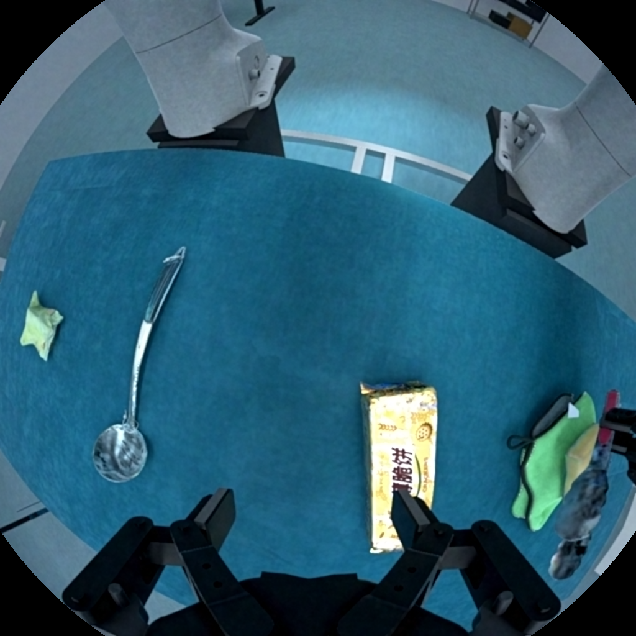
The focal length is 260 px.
### Find the distance between the green pouch located at (537, 487) and the camera.
[A] 19.6 centimetres
[B] 11.3 centimetres
[C] 3.8 centimetres
[D] 6.6 centimetres
[A]

### Which is the more faraway one, point (354, 145) or the silver ladle located at (121, 451)?
[A] point (354, 145)
[B] the silver ladle located at (121, 451)
[A]

### What's the camera-distance offset of point (548, 186) beyond point (459, 559)?
[A] 3.2 centimetres
[B] 6.7 centimetres
[C] 14.0 centimetres
[C]

### Say which is more distant from the camera: point (470, 554) or point (550, 180).
[A] point (470, 554)
[B] point (550, 180)
[B]

